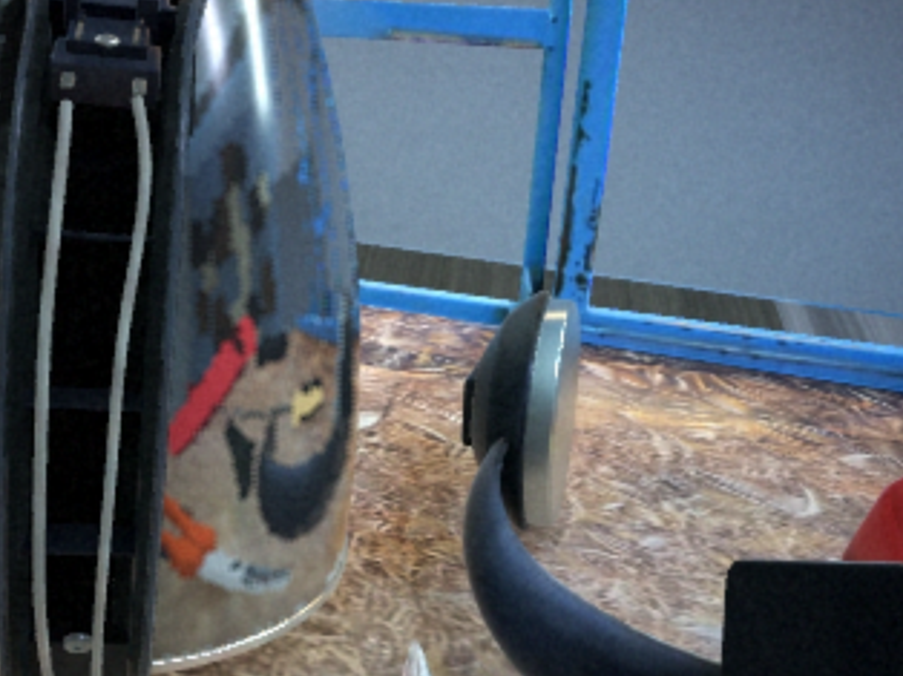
how far away is the spot at (x=553, y=424) from the camera in this shot
Roughly is fine. Use a full sentence.
Relative to the camera, the spot at (x=553, y=424) sits at a depth of 0.36 m.
Lateral offset, tool tip to the spot at (x=547, y=332)? Roughly is fine. Use a full sentence.
In the left-right direction, the spot at (x=547, y=332) is displaced from the claw by 0.09 m to the right.
Relative move from jaws to the spot at (x=642, y=668)? Roughly is fine. Use a full sentence.
To touch the spot at (x=642, y=668), the robot must shift its gripper 0.09 m to the right, 0.09 m down and 0.18 m forward.
I need the approach-axis distance from the fingertips to the spot at (x=547, y=332). Roughly is fine. Use a full sentence.
The along-axis distance from the fingertips to the spot at (x=547, y=332) works out to 0.29 m.
The spot at (x=553, y=424) sits on which side of the fingers, left or right? Use a full sentence.
From the hand's current position, the spot at (x=553, y=424) is to the right.
